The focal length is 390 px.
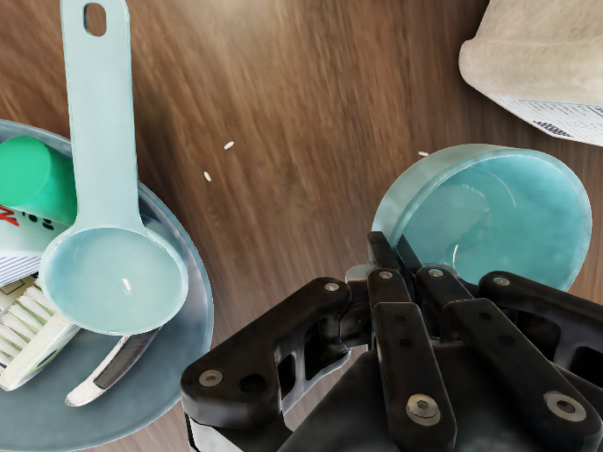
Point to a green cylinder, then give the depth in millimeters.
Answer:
(13, 176), 151 millimeters

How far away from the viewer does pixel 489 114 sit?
9.38 inches

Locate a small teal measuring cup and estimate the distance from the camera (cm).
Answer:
(118, 276), 20.2 cm

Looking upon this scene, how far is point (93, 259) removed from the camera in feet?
0.640

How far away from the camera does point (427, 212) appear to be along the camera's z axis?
8.28 inches

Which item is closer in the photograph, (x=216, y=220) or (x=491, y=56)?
(x=491, y=56)

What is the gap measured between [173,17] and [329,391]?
193 millimetres

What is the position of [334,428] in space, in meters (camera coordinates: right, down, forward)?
(0.006, 0.039, 0.074)

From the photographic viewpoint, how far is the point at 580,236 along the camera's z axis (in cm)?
16.8

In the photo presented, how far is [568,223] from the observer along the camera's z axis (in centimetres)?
17.3

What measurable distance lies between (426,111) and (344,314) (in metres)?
0.161

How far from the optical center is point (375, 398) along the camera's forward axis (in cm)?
8.1

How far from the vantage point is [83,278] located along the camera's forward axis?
192 millimetres

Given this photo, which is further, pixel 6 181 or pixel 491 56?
pixel 491 56

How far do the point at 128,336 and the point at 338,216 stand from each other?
141 millimetres

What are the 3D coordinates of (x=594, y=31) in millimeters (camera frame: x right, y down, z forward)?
(112, -74, 151)

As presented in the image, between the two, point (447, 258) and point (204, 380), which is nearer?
point (204, 380)

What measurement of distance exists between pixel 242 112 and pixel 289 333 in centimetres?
15.1

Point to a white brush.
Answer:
[34,335]

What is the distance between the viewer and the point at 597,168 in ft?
0.863
